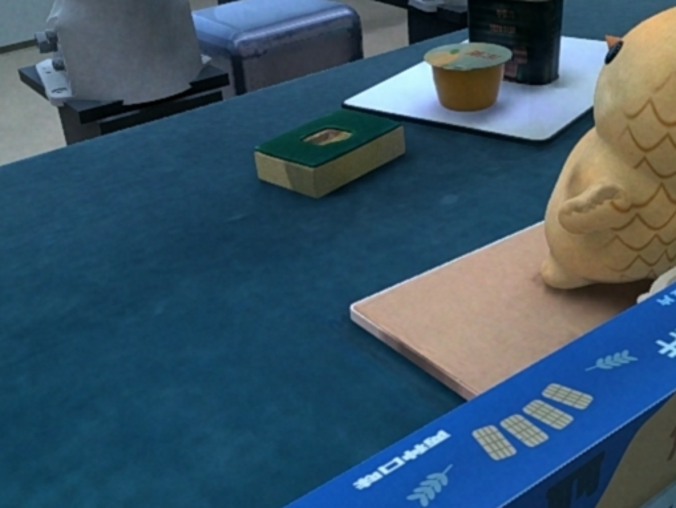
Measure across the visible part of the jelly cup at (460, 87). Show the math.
Real span ≈ 6.0 cm
Endpoints: (435, 89), (500, 86)
Span in pixels = √((500 − 435)² + (89 − 86)²) = 65 px
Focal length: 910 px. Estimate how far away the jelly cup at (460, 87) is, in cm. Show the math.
Depth = focal length × real span ÷ span in pixels = 910 × 6.0 ÷ 65 = 84.0 cm
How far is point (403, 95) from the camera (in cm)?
91.6
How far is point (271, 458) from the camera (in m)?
0.47
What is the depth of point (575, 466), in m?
0.32
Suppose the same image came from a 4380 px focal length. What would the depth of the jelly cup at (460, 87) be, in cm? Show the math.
Depth = focal length × real span ÷ span in pixels = 4380 × 6.0 ÷ 65 = 404.3 cm
